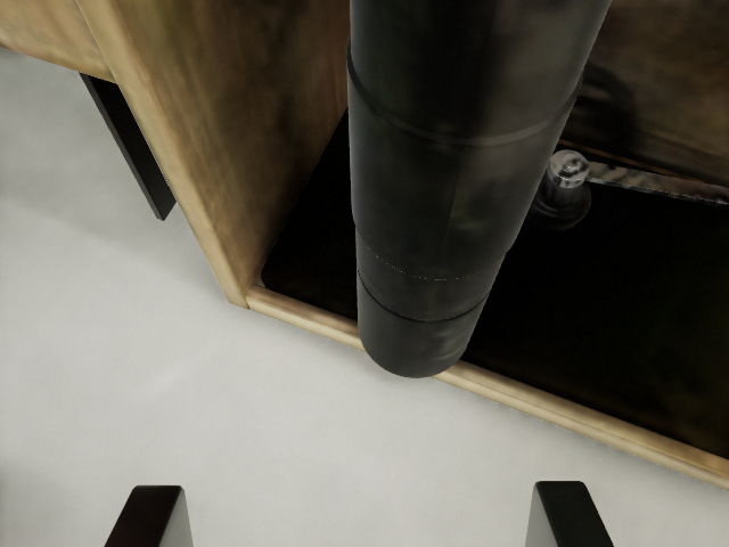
> What is the depth value of the black hand grinder at column 423, row 266? Reply in plain English.
The black hand grinder at column 423, row 266 sits about 12.5 cm away.
> Which is nearest the camera out of the surface at column 229, row 168 and the surface at column 701, row 184? Reply in plain English.
The nearer one is the surface at column 229, row 168.
> Check: the surface at column 278, row 357 nearer than 30 cm to camera?
yes
